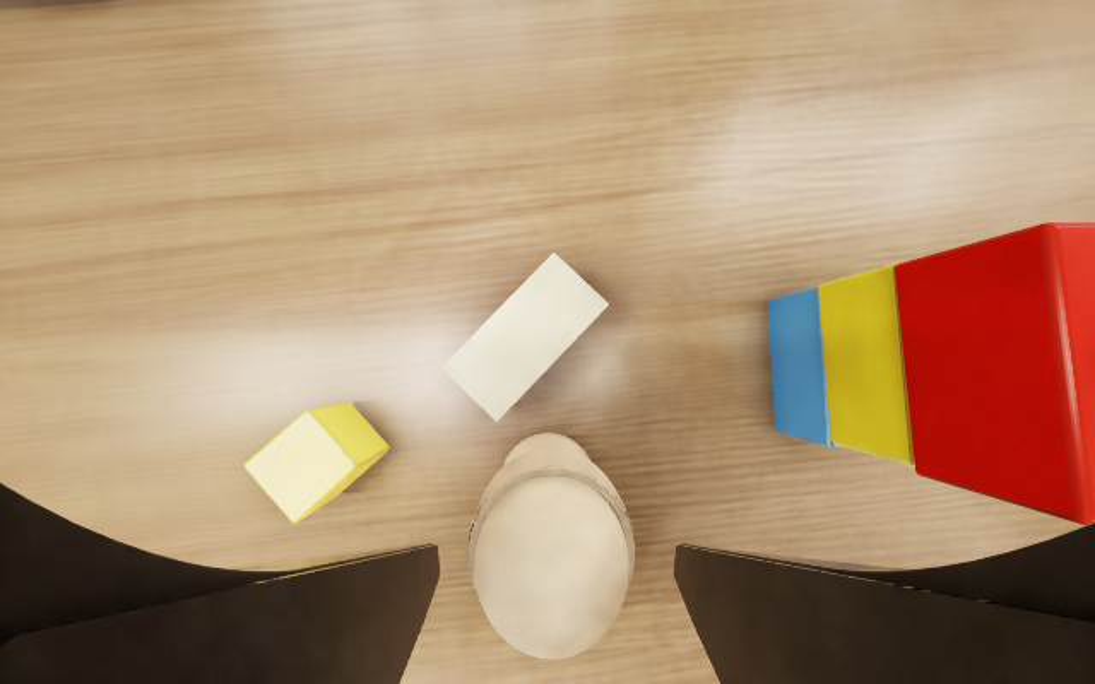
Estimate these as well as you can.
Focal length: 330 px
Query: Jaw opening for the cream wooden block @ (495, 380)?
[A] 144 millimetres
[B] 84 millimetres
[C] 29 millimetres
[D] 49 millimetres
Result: [C] 29 millimetres
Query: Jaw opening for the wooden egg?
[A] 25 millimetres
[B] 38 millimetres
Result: [B] 38 millimetres
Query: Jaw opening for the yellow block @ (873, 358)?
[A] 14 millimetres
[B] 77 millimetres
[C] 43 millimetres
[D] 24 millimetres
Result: [D] 24 millimetres
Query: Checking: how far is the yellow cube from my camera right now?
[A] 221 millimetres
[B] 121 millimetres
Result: [B] 121 millimetres
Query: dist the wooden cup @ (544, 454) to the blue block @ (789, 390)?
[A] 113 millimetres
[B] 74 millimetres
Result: [A] 113 millimetres
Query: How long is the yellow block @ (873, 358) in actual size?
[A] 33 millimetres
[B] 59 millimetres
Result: [B] 59 millimetres
